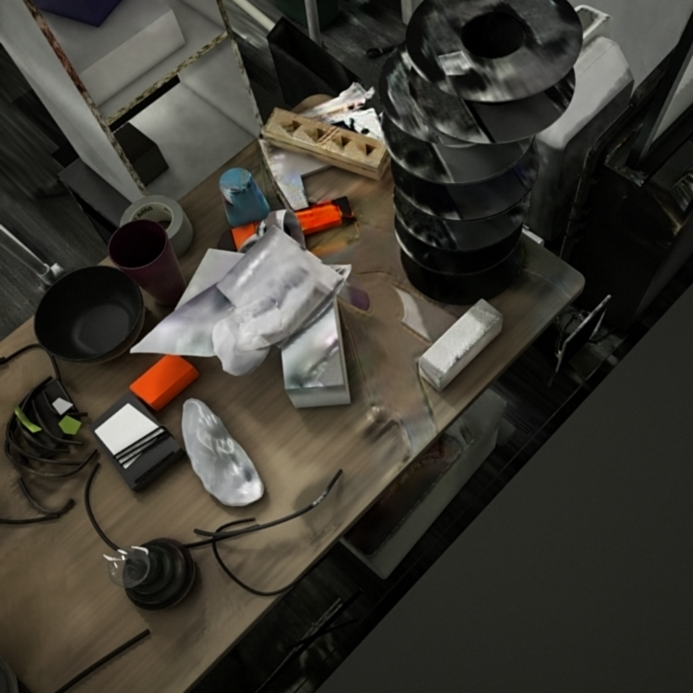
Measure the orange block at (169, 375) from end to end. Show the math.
Actual span ≈ 8.6 cm
Edge pixels: (142, 399), (187, 361)
Apparent span = √((187 − 142)² + (399 − 361)²) = 59 px
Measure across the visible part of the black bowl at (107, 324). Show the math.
Actual span ≈ 17.8 cm
Edge pixels: (34, 314), (144, 314)
Apparent span = 144 − 34 = 110 px
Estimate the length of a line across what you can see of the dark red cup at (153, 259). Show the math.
Actual span ≈ 8.4 cm
Edge pixels: (134, 281), (169, 241)
Apparent span = √((169 − 134)² + (281 − 241)²) = 53 px
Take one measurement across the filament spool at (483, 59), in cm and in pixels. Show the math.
Actual span ≈ 18.5 cm
Edge pixels: (409, 59), (577, 59)
Apparent span = 577 − 409 = 168 px
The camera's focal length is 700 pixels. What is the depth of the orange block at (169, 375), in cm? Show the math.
Depth = focal length × actual span ÷ apparent span = 700 × 8.6 ÷ 59 = 102.0 cm
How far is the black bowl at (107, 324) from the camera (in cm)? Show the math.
Depth = focal length × actual span ÷ apparent span = 700 × 17.8 ÷ 110 = 113.3 cm
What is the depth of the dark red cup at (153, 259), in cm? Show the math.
Depth = focal length × actual span ÷ apparent span = 700 × 8.4 ÷ 53 = 110.9 cm
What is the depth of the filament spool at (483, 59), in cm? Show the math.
Depth = focal length × actual span ÷ apparent span = 700 × 18.5 ÷ 168 = 77.1 cm
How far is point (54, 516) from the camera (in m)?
1.01
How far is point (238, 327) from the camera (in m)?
1.02
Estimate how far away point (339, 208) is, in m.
1.19
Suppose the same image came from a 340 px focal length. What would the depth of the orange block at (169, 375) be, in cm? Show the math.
Depth = focal length × actual span ÷ apparent span = 340 × 8.6 ÷ 59 = 49.6 cm
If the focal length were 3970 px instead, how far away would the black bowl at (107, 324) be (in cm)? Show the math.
Depth = focal length × actual span ÷ apparent span = 3970 × 17.8 ÷ 110 = 642.4 cm
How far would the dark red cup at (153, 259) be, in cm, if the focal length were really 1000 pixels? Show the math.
Depth = focal length × actual span ÷ apparent span = 1000 × 8.4 ÷ 53 = 158.5 cm
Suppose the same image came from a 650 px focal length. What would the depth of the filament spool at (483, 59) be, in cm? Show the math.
Depth = focal length × actual span ÷ apparent span = 650 × 18.5 ÷ 168 = 71.6 cm
